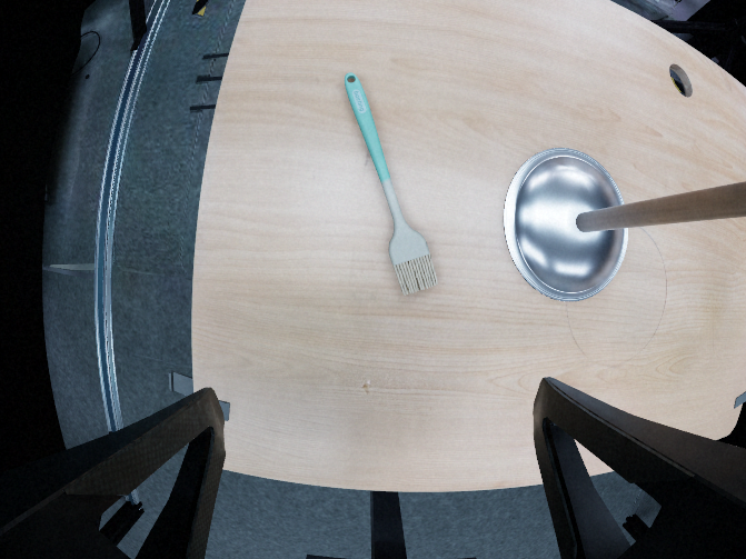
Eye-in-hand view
(1) Fingertips to the spot at pixel (667,222): how far? Report lengths in centimeters.
Solution: 21.2 cm
(2) After going 40 cm forward, am I still short of the silver metal kitchenware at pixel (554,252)?
Solution: no
(3) How far do I need to slide sideways to line up with the spot at pixel (356,327)? Report lengths in centimeters.
Solution: left 1.4 cm
(4) Relative to my fingertips, how far to the side is the silver metal kitchenware? Report lengths in centimeters.
Solution: right 15.8 cm
